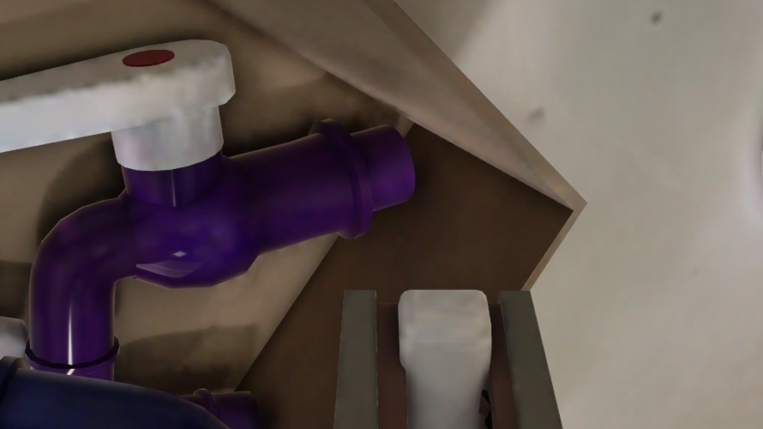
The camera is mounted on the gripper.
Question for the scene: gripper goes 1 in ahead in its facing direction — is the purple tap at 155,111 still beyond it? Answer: yes
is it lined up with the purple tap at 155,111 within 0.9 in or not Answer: no
